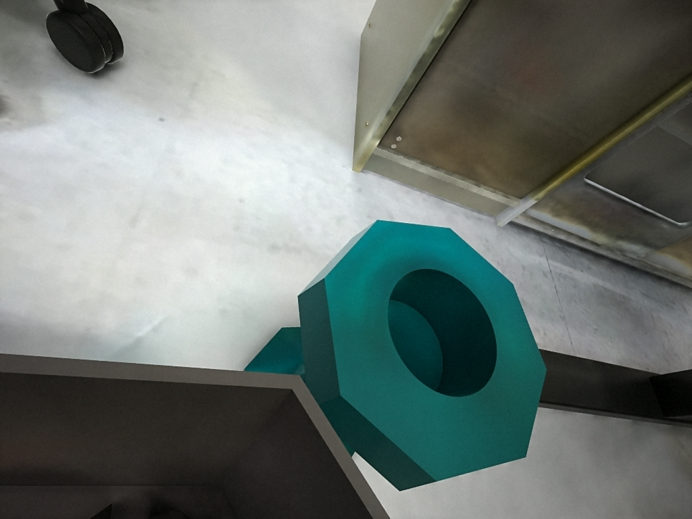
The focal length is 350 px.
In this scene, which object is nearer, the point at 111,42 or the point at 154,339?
the point at 154,339

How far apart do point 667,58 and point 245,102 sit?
492 millimetres

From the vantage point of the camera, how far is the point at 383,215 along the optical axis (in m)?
0.49

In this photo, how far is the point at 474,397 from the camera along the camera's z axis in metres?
0.16

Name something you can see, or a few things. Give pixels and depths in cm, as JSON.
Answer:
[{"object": "teal spool-shaped stand", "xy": [471, 365], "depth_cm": 19.1}, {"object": "chair", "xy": [78, 35], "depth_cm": 36.6}]

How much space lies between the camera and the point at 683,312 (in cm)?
71.2

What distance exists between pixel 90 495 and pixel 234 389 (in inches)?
10.60

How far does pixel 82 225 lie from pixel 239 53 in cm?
36.2

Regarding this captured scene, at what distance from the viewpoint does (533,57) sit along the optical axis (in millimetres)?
366

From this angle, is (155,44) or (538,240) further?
(538,240)

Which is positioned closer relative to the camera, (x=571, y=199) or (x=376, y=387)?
(x=376, y=387)

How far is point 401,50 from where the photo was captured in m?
0.44

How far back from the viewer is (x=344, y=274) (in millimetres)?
162

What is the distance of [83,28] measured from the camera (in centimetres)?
36.7

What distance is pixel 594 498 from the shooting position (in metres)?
0.42

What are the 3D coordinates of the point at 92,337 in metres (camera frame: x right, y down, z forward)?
(-0.212, 0.065, 0.291)

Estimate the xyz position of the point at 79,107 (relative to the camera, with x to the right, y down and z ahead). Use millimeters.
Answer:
(-294, -168, 384)

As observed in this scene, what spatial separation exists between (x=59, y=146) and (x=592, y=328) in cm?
76.1
